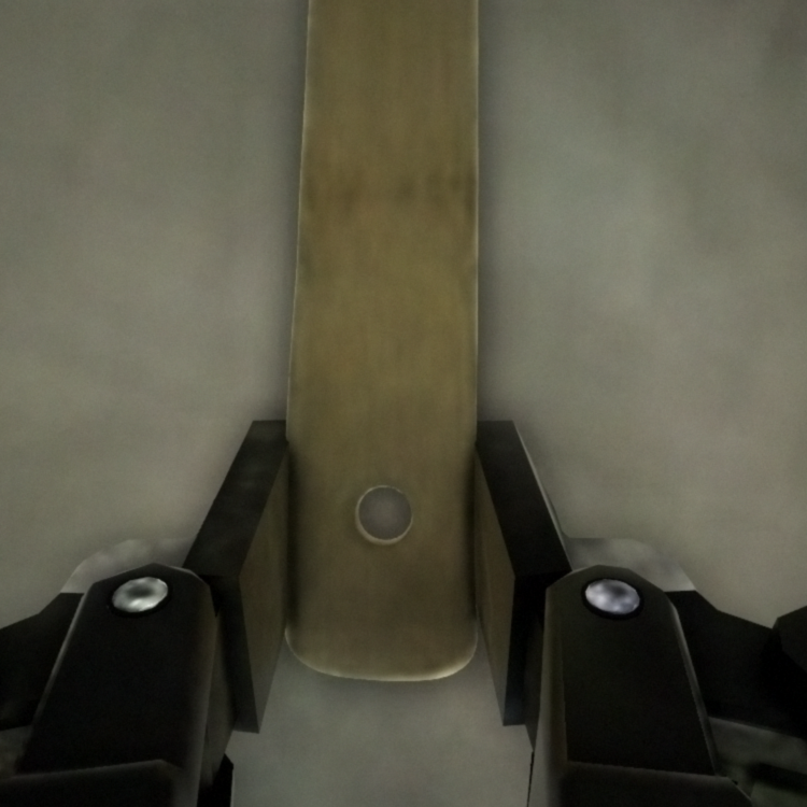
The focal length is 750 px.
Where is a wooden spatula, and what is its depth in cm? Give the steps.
Pixel: (380, 386)
Edges: (291, 340), (477, 340)
Size in the image = 477 - 291 = 186 px
Physical size ≈ 2.5 cm
Depth = focal length * physical size / size in the image = 750 * 2.5 / 186 = 10.1 cm
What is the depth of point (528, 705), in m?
0.079
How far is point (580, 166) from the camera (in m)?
0.133
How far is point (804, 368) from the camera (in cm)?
13.3
